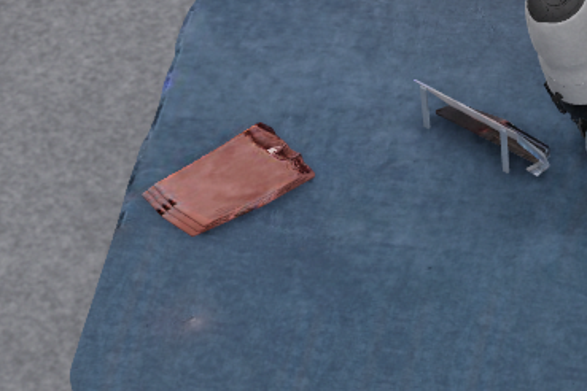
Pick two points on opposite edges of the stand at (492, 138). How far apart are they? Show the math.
True size ≈ 17.0 cm
Opposite edges: (421, 99), (546, 169)
Size in pixels = √((546 - 421)² + (169 - 99)²) = 143 px
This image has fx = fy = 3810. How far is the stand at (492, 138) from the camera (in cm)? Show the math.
Distance from the camera = focal length · true size / size in pixels = 3810 · 17.0 / 143 = 452.9 cm
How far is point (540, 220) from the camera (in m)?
4.431
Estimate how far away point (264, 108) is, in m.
4.582
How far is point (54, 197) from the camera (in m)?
5.519
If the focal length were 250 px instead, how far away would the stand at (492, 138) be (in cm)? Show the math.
Distance from the camera = focal length · true size / size in pixels = 250 · 17.0 / 143 = 29.7 cm
